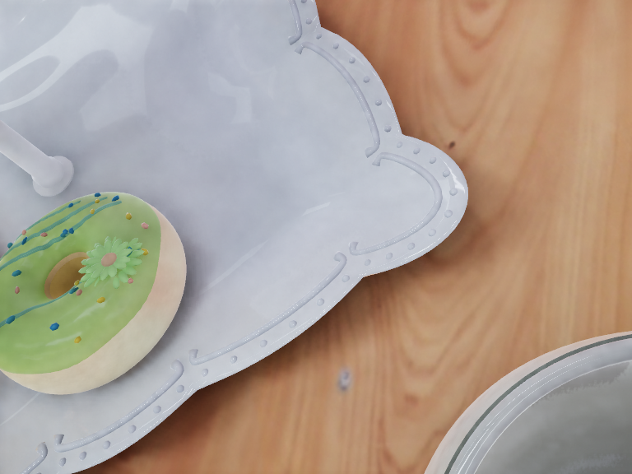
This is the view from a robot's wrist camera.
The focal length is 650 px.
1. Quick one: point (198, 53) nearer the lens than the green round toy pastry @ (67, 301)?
no
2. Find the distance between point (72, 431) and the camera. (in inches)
8 inches
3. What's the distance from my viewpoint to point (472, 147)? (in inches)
9 inches
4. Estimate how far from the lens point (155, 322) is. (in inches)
8 inches
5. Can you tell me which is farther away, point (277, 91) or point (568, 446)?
point (277, 91)
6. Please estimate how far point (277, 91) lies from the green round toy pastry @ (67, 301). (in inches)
4 inches
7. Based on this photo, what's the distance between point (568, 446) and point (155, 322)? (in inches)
5 inches
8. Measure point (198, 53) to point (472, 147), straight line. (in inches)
5 inches
